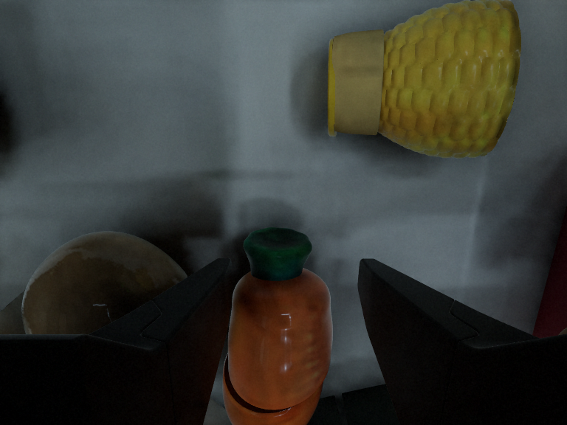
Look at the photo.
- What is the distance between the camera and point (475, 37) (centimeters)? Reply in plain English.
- Looking through the camera, point (475, 37) is about 8 cm away.
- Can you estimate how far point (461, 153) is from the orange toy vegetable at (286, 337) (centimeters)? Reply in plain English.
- In the real scene, the orange toy vegetable at (286, 337) and point (461, 153) are separated by 7 cm, point to point.
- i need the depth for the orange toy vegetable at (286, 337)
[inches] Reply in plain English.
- The distance between the lens and the orange toy vegetable at (286, 337) is 4 in.
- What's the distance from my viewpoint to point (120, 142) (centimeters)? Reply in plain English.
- Looking through the camera, point (120, 142) is about 12 cm away.
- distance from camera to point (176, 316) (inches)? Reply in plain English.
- The distance from the camera to point (176, 316) is 3 in.
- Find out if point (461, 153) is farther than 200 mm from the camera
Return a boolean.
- False
